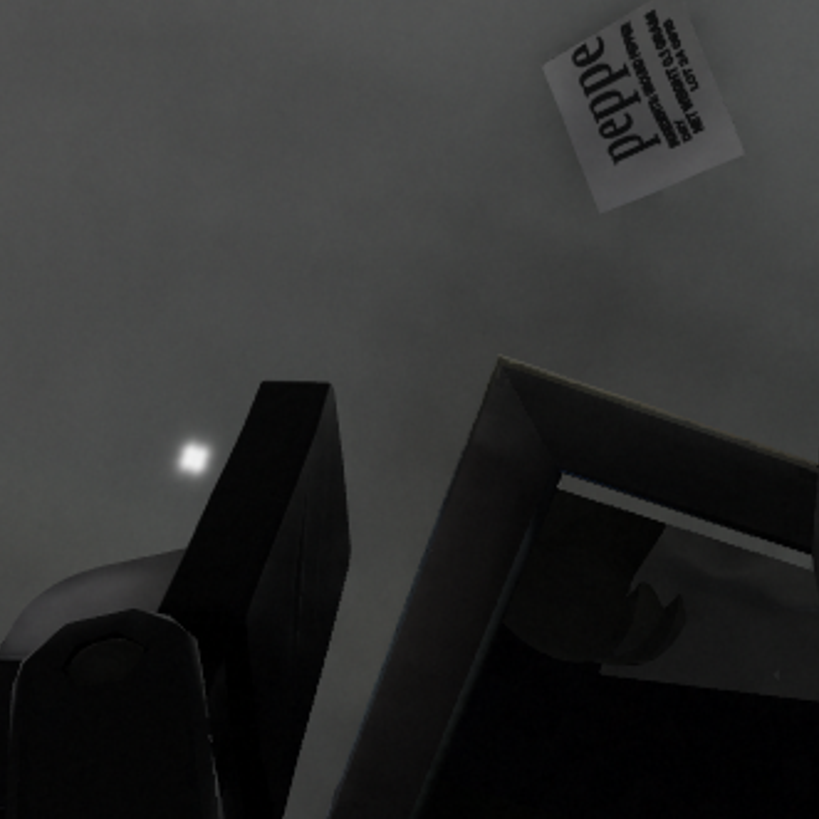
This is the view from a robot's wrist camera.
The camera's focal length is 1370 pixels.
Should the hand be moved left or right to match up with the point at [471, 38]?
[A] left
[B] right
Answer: A
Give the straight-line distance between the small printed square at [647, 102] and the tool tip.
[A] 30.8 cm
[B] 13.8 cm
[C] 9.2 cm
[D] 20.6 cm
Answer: C
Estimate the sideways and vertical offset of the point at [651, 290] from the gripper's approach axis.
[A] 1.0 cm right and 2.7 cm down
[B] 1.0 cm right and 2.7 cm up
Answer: A
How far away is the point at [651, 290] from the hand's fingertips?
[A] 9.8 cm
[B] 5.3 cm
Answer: A
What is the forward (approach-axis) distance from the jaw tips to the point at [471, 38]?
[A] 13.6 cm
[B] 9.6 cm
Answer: B
